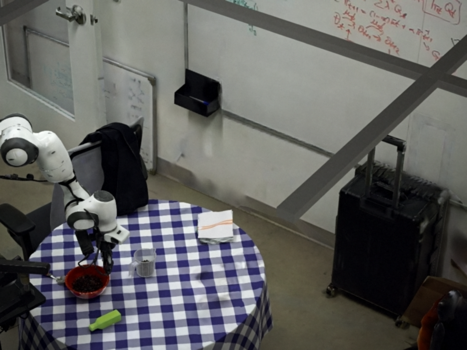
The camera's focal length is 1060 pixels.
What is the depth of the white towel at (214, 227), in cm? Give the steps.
True size ≈ 15.1 cm
Edges: (195, 229), (232, 226)
Size in the image = sqrt((232 - 195)^2 + (229 - 226)^2) = 37 px
Distance from the camera = focal length * true size / size in the image = 1060 * 15.1 / 37 = 432.6 cm
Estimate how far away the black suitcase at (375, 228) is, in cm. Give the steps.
True size ≈ 48.3 cm
Edges: (335, 222), (441, 239)
Size in the image = sqrt((441 - 335)^2 + (239 - 222)^2) = 107 px
Distance from the camera = focal length * true size / size in the image = 1060 * 48.3 / 107 = 478.5 cm
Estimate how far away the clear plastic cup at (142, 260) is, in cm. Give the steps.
True size ≈ 10.8 cm
Edges: (142, 248), (142, 276)
Size in the image = 276 - 248 = 28 px
Distance from the camera = focal length * true size / size in the image = 1060 * 10.8 / 28 = 408.9 cm
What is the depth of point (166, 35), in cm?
528.3
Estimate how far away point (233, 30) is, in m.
4.99
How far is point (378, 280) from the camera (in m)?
4.82
